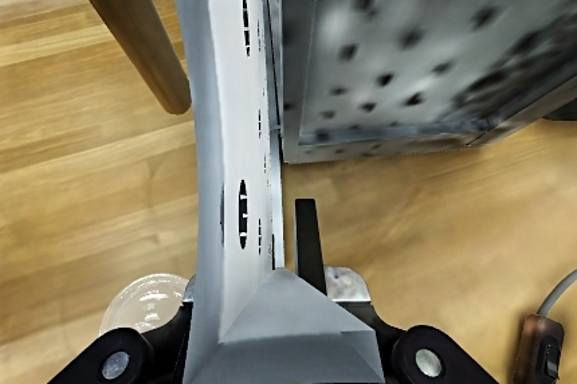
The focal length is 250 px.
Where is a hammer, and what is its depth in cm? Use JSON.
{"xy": [122, 20], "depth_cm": 11.8}
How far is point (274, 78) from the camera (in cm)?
28.9
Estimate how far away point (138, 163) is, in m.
0.261
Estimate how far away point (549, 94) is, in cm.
17.3
